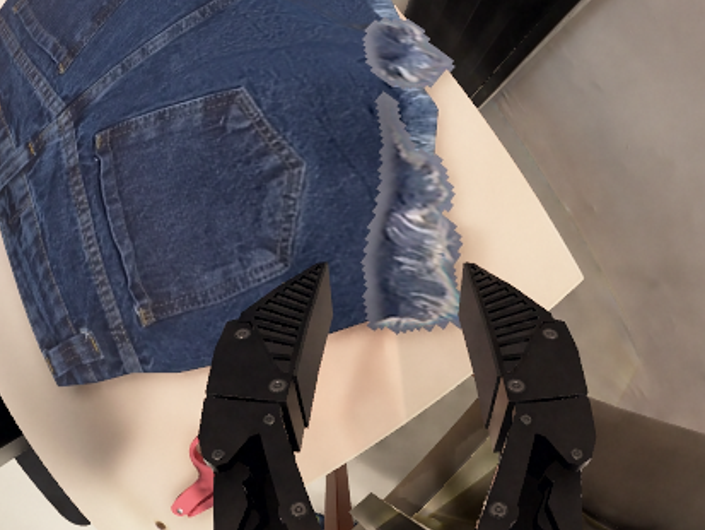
Q: Is the spot at pixel x=214, y=120 located on the left relative to the gripper in this image? Reply YES or NO.
A: YES
Q: How far from the tips of my gripper is the spot at pixel x=55, y=313?
A: 227mm
Q: How far up or down in the gripper frame must the TCP shift to be aligned with the spot at pixel x=214, y=120?
A: up by 64mm
Q: please estimate depth for the spot at pixel x=214, y=120
A: 212mm
